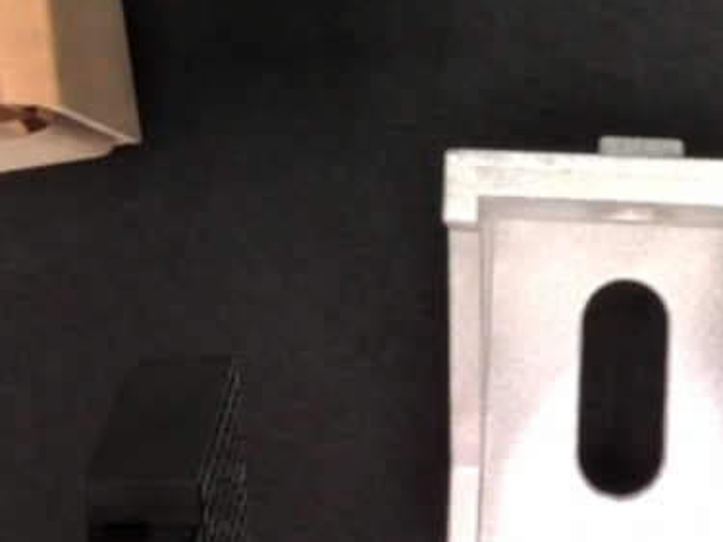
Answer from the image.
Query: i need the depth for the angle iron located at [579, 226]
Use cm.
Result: ~22.3 centimeters
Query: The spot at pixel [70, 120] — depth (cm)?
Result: ~20.5 centimeters
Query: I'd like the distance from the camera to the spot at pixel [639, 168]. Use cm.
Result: ~18.7 centimeters
